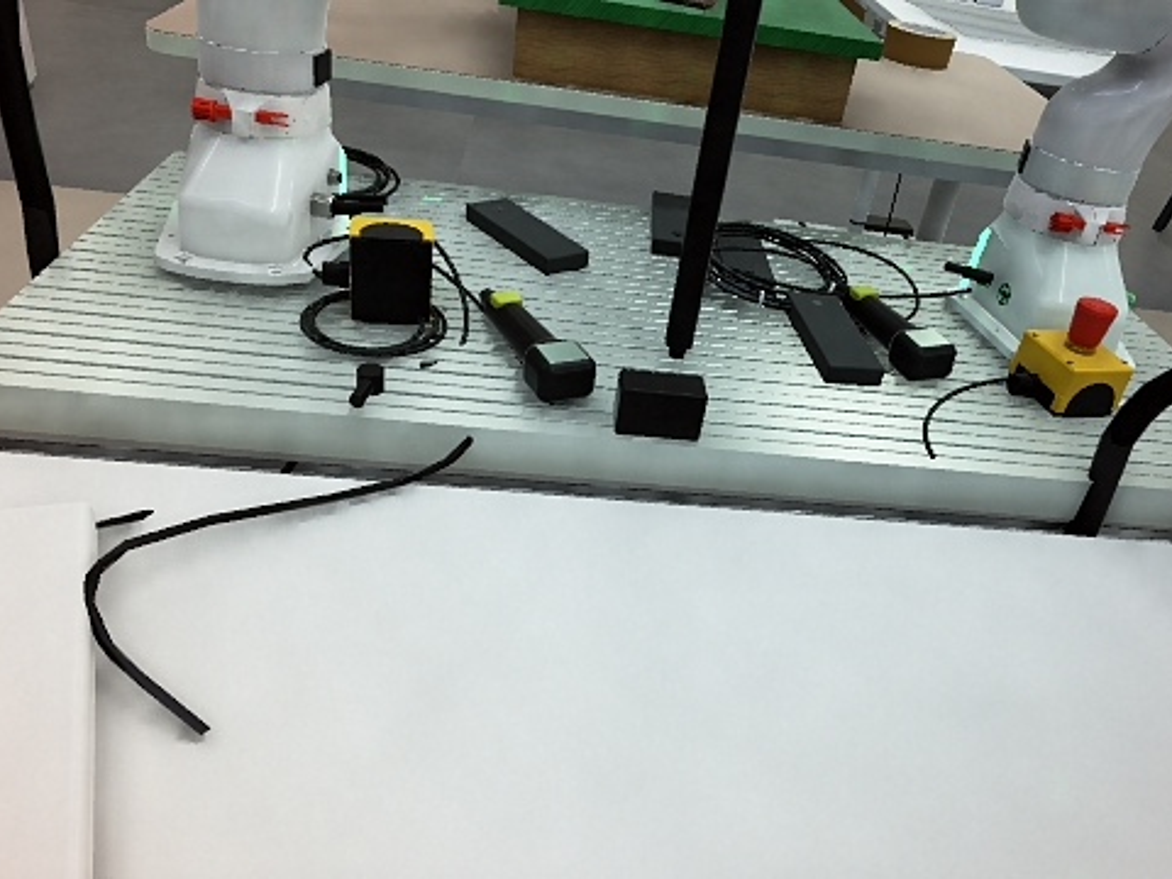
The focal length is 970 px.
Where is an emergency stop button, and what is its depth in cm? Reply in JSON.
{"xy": [1092, 382], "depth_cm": 89.5}
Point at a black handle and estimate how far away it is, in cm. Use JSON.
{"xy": [570, 360], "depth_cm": 77.9}
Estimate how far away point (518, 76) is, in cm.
113.5
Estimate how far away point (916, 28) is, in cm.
157.9
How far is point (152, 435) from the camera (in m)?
0.74
